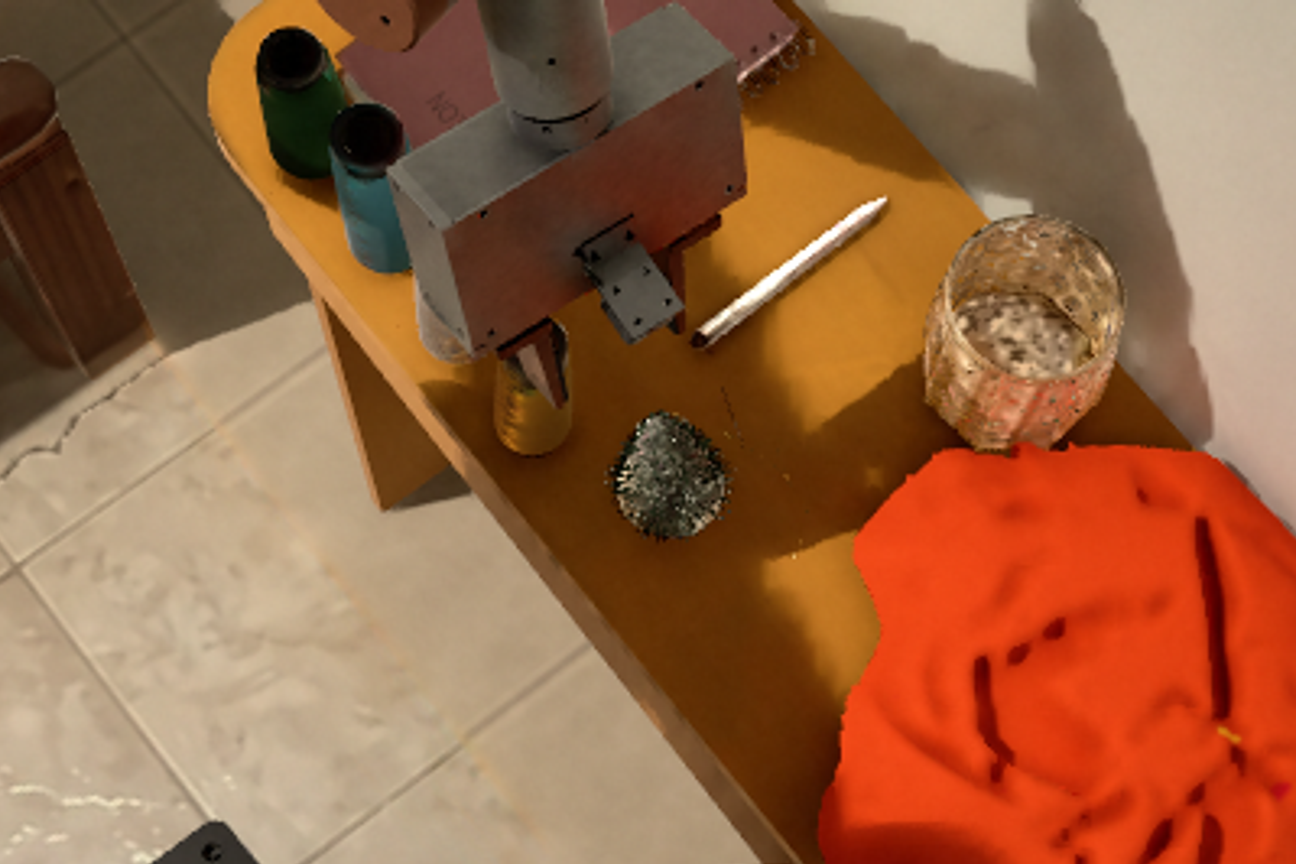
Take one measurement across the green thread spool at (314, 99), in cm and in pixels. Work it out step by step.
Physical size ≈ 4.2 cm
Opposite edges: (263, 110), (343, 94)
Size in pixels = √((343 - 263)² + (110 - 94)²) = 82 px
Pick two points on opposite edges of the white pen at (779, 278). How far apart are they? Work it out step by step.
Physical size ≈ 12.5 cm
Opposite edges: (707, 334), (885, 198)
Size in pixels = √((885 - 707)² + (334 - 198)²) = 224 px
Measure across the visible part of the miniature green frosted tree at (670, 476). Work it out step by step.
Physical size ≈ 6.0 cm
Opposite edges: (628, 519), (710, 437)
Size in pixels = √((710 - 628)² + (519 - 437)²) = 116 px
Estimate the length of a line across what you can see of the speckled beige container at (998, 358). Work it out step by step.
Physical size ≈ 9.8 cm
Opposite edges: (922, 332), (1120, 332)
Size in pixels = 1120 - 922 = 198 px
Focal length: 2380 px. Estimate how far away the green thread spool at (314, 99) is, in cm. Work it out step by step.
Depth = focal length · physical size / size in pixels = 2380 · 4.2 / 82 = 121.9 cm
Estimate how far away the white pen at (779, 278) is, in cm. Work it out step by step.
Depth = focal length · physical size / size in pixels = 2380 · 12.5 / 224 = 132.8 cm
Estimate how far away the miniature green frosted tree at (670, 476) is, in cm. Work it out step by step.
Depth = focal length · physical size / size in pixels = 2380 · 6.0 / 116 = 123.1 cm
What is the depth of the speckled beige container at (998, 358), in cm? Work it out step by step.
Depth = focal length · physical size / size in pixels = 2380 · 9.8 / 198 = 117.8 cm
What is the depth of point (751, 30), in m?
1.278
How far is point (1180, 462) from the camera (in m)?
1.205
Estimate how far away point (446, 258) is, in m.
0.955
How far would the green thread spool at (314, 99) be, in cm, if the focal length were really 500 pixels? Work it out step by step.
Depth = focal length · physical size / size in pixels = 500 · 4.2 / 82 = 25.6 cm
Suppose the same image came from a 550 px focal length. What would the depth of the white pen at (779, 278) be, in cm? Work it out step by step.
Depth = focal length · physical size / size in pixels = 550 · 12.5 / 224 = 30.7 cm
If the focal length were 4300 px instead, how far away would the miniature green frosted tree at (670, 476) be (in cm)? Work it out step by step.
Depth = focal length · physical size / size in pixels = 4300 · 6.0 / 116 = 222.4 cm
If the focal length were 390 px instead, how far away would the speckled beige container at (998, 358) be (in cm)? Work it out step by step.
Depth = focal length · physical size / size in pixels = 390 · 9.8 / 198 = 19.3 cm
